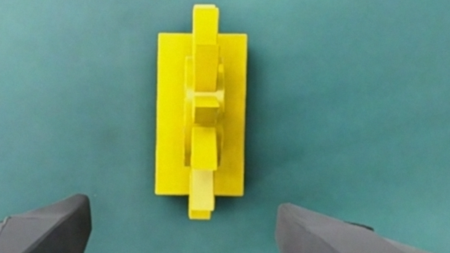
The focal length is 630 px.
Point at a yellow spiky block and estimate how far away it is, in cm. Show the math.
Position in the image: (195, 142)
Endpoints: (199, 218), (203, 5)
Size in pixels = √((203 - 199)² + (218 - 5)²) = 213 px
Physical size ≈ 5.8 cm
Distance = focal length × physical size / size in pixels = 630 × 5.8 / 213 = 17.2 cm
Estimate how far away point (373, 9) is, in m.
0.20
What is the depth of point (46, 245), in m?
0.12
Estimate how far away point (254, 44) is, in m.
0.20
